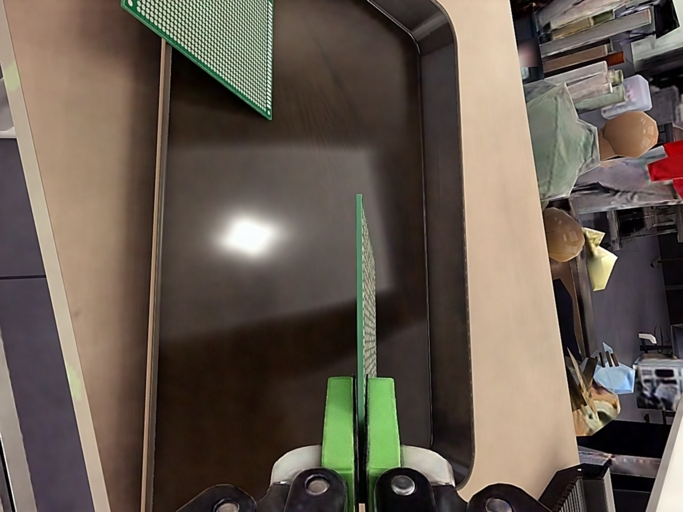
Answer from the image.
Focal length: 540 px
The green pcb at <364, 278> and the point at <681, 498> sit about 1.46 metres from each other.
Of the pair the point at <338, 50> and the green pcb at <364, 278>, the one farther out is the point at <338, 50>.
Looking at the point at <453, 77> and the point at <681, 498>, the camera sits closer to the point at <453, 77>.
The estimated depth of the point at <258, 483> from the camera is 0.29 metres.
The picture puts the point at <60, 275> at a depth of 0.23 metres.
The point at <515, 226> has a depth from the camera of 0.62 metres.
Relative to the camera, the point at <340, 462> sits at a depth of 0.12 metres.
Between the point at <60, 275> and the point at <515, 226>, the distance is 0.51 metres.
